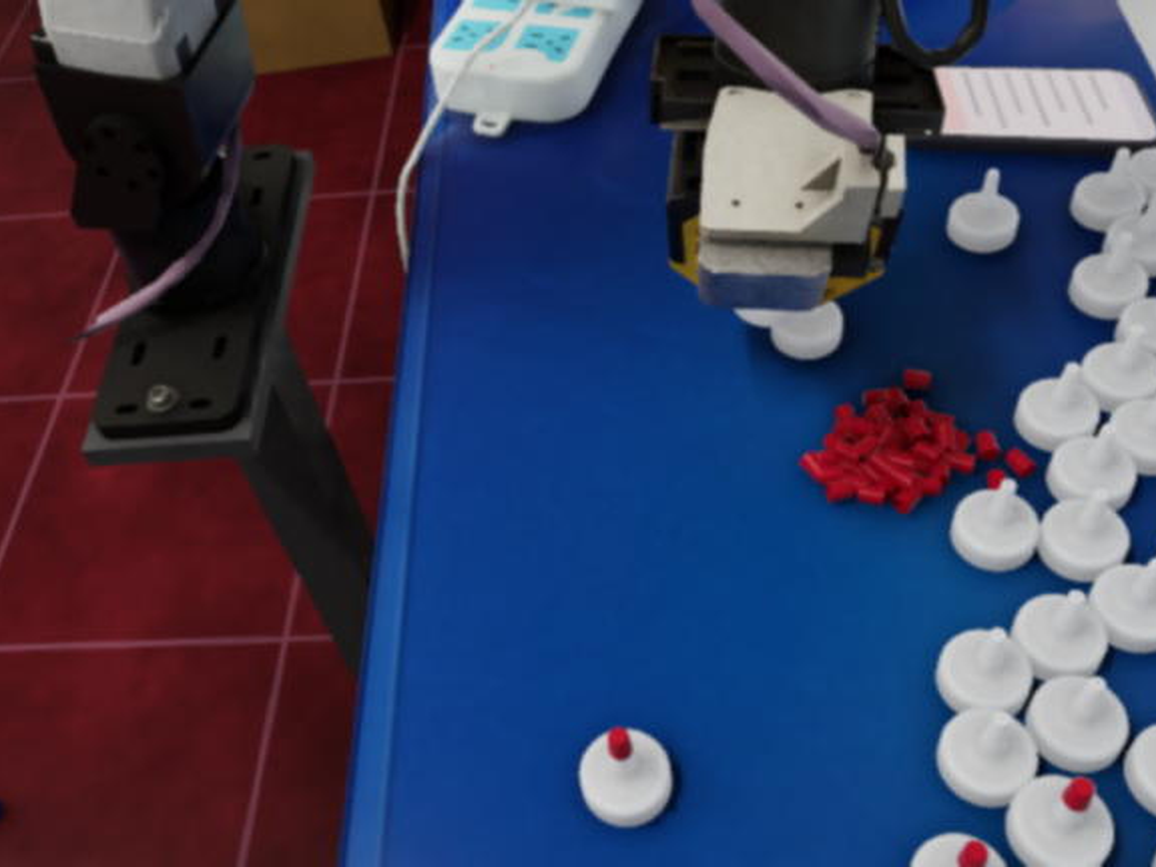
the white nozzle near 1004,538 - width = 3.3 cm.
